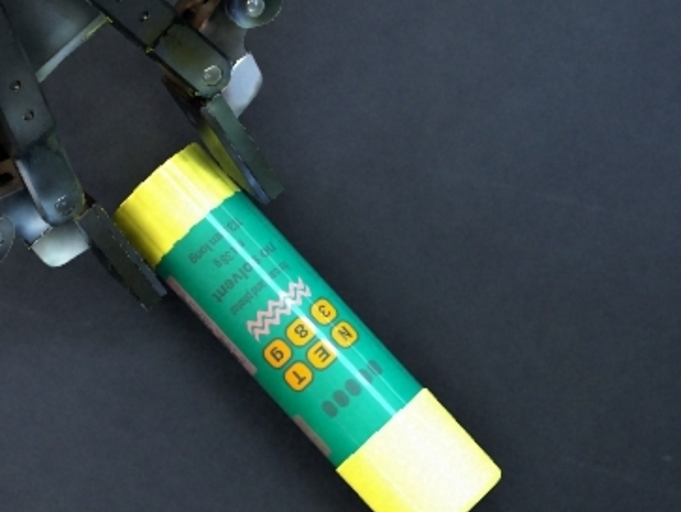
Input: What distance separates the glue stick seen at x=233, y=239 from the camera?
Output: Looks like 65.7 centimeters.
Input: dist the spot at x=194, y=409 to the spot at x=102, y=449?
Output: Approximately 2.6 centimeters.
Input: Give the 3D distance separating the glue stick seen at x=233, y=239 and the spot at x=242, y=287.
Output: 1.2 centimeters or so.
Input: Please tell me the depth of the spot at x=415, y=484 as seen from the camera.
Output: Roughly 65.1 centimeters from the viewpoint.
